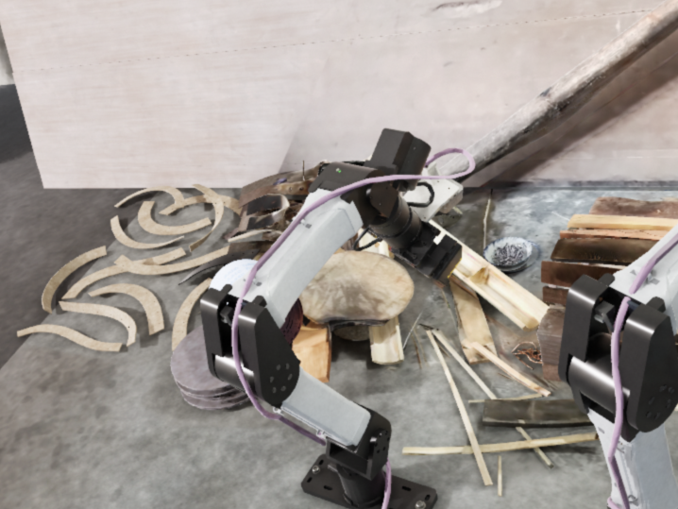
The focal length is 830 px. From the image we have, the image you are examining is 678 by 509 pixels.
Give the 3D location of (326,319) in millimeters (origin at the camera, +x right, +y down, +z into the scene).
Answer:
(-22, 111, 1426)

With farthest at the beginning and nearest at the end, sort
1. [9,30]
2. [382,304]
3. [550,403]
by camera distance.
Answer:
[9,30] > [382,304] > [550,403]

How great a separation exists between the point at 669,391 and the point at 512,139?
0.923m

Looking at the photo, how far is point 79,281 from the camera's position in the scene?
186.4cm

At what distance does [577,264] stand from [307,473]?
0.509m

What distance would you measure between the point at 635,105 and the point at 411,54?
0.446 metres

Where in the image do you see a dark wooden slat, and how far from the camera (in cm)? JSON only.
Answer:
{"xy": [497, 411], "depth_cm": 126.7}

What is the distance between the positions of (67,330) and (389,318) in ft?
2.379

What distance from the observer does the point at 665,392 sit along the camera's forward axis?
76.2cm

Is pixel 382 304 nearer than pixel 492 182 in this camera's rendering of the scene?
Yes

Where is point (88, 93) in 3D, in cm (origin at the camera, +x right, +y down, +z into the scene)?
(-64.7, -41.7, 212.3)

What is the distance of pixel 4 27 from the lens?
2.159 meters

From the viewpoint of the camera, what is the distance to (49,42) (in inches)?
83.19

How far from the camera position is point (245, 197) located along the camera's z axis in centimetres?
179.6

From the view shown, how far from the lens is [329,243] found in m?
0.983

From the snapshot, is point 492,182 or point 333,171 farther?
point 492,182

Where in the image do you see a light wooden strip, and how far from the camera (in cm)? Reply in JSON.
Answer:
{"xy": [575, 437], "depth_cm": 119.4}

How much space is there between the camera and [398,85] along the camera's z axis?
1.766 m

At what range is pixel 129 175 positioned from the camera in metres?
2.169
